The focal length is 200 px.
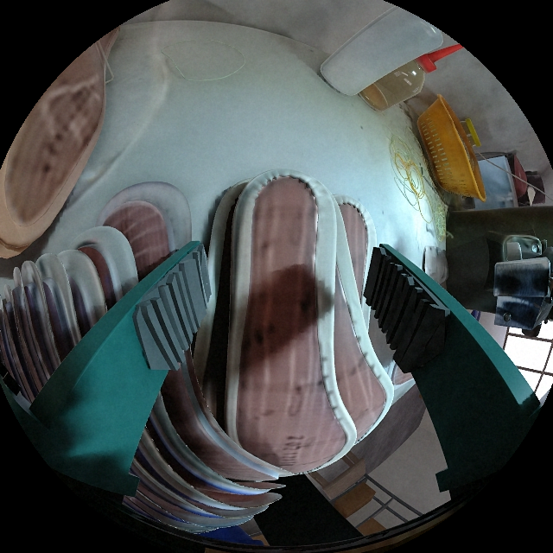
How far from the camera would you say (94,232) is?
0.228 feet

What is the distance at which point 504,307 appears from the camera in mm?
76

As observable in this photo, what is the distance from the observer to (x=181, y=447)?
7.0 cm

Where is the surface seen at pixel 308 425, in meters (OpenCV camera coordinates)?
(0.017, 0.079, 0.088)

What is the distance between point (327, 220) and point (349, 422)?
0.112m

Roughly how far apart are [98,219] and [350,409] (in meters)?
0.189

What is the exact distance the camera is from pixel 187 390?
0.077 metres

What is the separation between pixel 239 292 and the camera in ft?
0.316

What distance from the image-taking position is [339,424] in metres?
0.089

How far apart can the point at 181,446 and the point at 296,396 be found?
0.066 metres

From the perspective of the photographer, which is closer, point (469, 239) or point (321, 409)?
point (321, 409)

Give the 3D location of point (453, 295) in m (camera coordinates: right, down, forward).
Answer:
(0.346, 0.036, 0.294)

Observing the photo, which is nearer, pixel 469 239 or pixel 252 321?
pixel 252 321

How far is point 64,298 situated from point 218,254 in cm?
8.4

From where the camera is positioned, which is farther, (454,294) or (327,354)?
(454,294)

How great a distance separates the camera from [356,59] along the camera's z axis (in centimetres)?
10.7

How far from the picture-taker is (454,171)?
0.679ft
